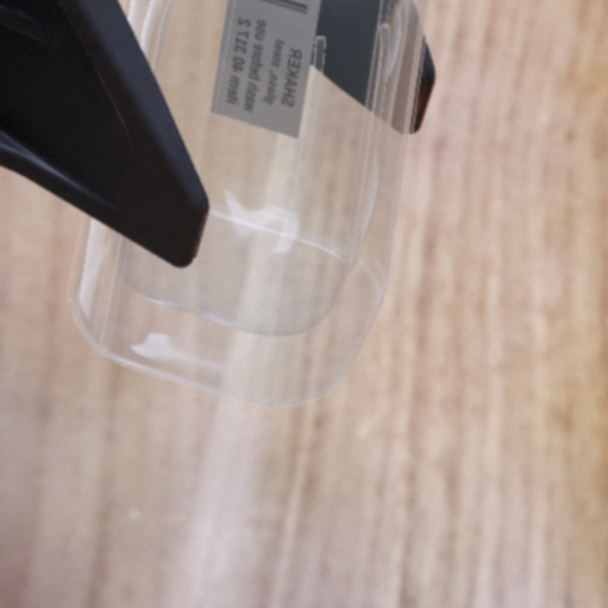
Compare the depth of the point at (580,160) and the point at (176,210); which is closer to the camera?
the point at (176,210)

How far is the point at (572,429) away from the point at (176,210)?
174 mm

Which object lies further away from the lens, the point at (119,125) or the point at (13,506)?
the point at (13,506)

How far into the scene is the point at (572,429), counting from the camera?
696 mm

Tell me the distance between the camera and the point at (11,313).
704 mm

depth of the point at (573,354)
713 mm

